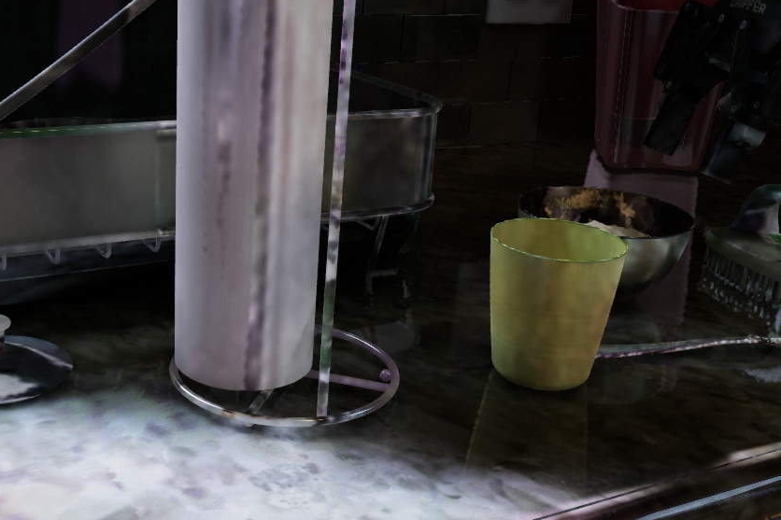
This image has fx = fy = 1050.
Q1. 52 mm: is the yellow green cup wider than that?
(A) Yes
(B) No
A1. A

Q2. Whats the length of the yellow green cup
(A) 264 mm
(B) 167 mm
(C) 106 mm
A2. C

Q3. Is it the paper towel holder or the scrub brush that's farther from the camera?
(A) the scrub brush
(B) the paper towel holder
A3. A

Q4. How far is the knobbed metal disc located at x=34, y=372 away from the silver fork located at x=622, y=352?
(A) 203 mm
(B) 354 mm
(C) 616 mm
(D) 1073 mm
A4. B

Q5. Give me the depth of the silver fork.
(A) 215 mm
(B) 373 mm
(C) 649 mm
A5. C

